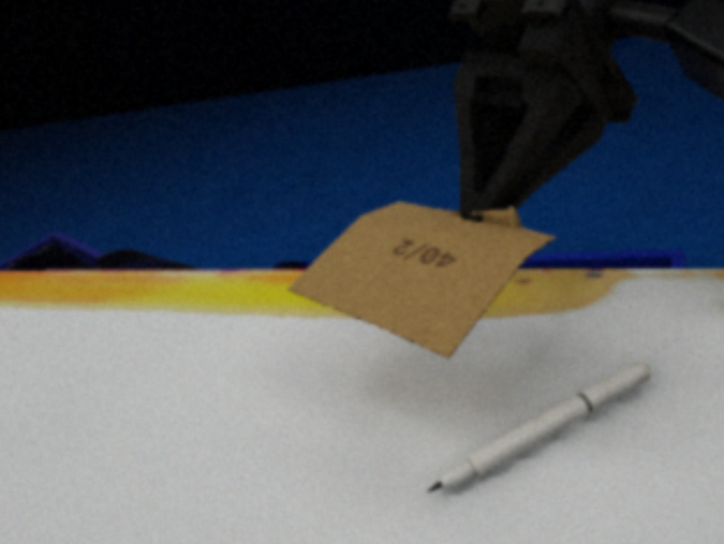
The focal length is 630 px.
viewer distance to the white marker pen at (x=491, y=452):
29.4 cm
the spot at pixel (x=114, y=306) vs the spot at pixel (x=186, y=540) farther:
The spot at pixel (x=114, y=306)
farther of the spot at pixel (x=537, y=204) and the spot at pixel (x=417, y=278):
The spot at pixel (x=537, y=204)
viewer distance to the brown paper slip at (x=431, y=283):
29.7 cm
the brown paper slip at (x=431, y=283) ↔ the white marker pen at (x=491, y=452) distance:
8.6 cm
estimated 3D distance, the spot at pixel (x=537, y=204) to the spot at pixel (x=257, y=508):
186.1 cm
the spot at pixel (x=639, y=15) depth from viewpoint:
30.3 cm
